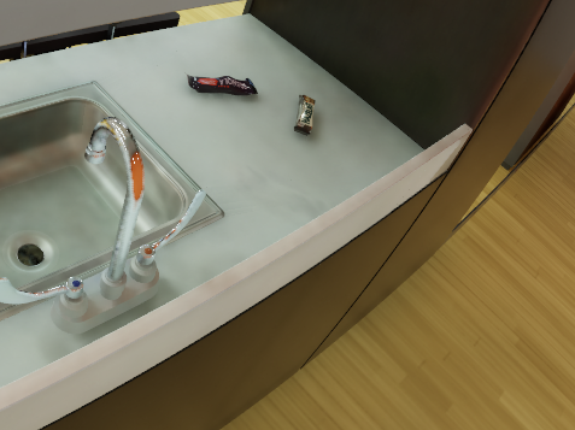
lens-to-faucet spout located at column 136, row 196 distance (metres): 0.541
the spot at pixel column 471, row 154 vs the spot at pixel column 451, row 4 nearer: spot at pixel column 451, row 4
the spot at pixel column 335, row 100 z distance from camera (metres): 1.197
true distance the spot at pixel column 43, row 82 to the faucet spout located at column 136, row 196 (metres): 0.505
